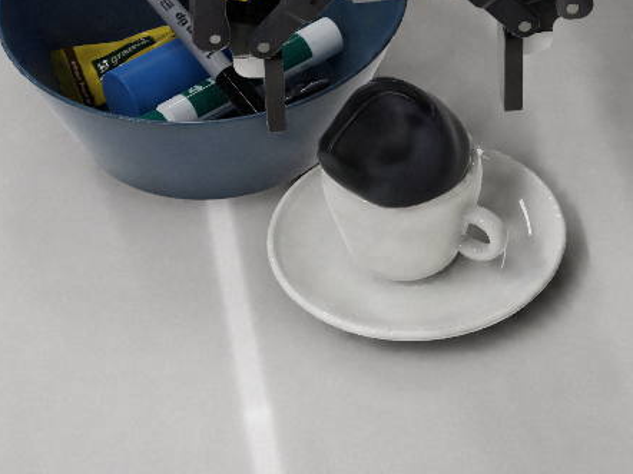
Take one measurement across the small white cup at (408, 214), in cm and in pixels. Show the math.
Actual size ≈ 5.6 cm
Opposite edges: (341, 231), (478, 197)
Size in the image = √((478 - 341)² + (231 - 197)²) = 141 px
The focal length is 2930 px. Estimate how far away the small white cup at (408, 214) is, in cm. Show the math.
Depth = focal length × actual size / size in the image = 2930 × 5.6 / 141 = 116.4 cm
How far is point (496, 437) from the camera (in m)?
1.128
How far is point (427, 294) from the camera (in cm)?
118.2
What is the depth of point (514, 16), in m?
1.110
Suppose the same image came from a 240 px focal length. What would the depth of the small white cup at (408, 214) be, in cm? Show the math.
Depth = focal length × actual size / size in the image = 240 × 5.6 / 141 = 9.5 cm
